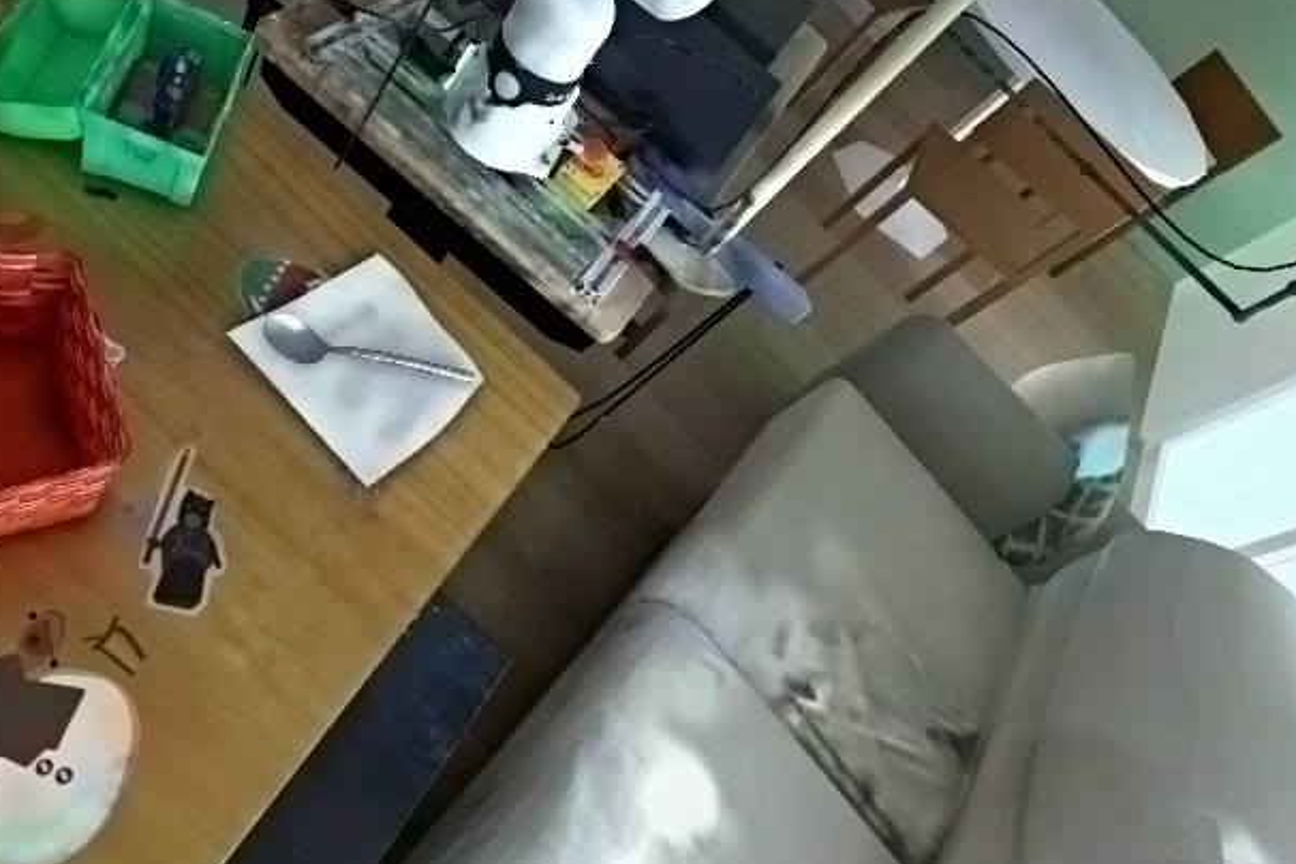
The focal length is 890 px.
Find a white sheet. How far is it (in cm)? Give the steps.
Location: (375, 403)
Opposite edges: (305, 295), (434, 436)
Size in pixels = √((434 − 305)² + (436 − 295)²) = 191 px
True size ≈ 13.8 cm
Depth = focal length × true size / size in pixels = 890 × 13.8 / 191 = 64.3 cm
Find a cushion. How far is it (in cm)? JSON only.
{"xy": [1008, 546], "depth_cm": 186.9}
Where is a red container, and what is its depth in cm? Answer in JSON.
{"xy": [20, 415], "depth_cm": 51.3}
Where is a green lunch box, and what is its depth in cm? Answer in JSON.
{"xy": [48, 82], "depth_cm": 63.1}
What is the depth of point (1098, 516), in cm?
171.4
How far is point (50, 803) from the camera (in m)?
0.43
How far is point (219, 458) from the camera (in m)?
0.56
